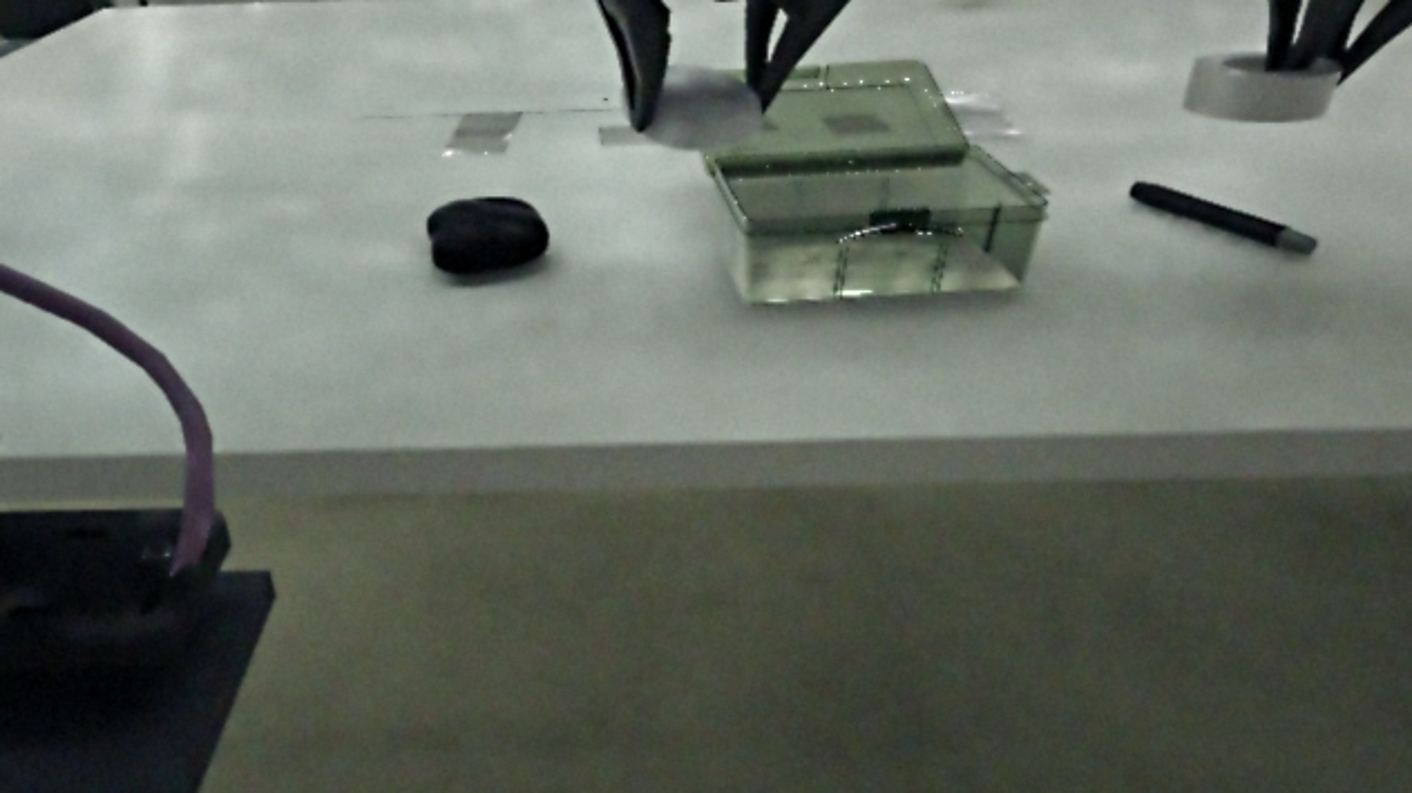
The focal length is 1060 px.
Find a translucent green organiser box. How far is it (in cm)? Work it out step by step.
Position in the image: (890, 150)
Endpoints: (715, 190), (1011, 172)
Span in pixels = √((1011 − 715)² + (190 − 172)²) = 297 px
Actual span ≈ 17.0 cm
Depth = focal length × actual span ÷ span in pixels = 1060 × 17.0 ÷ 297 = 60.7 cm
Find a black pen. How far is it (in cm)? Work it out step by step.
Position in the image: (1225, 224)
Endpoints: (1131, 188), (1279, 236)
Span in pixels = √((1279 − 1131)² + (236 − 188)²) = 156 px
Actual span ≈ 10.2 cm
Depth = focal length × actual span ÷ span in pixels = 1060 × 10.2 ÷ 156 = 69.3 cm
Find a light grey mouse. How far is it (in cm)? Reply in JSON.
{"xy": [709, 92], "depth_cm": 52.9}
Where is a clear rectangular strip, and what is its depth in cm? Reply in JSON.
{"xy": [494, 130], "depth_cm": 87.3}
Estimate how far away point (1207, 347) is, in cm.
52.8
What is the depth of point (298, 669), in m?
1.475
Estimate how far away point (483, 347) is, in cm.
55.7
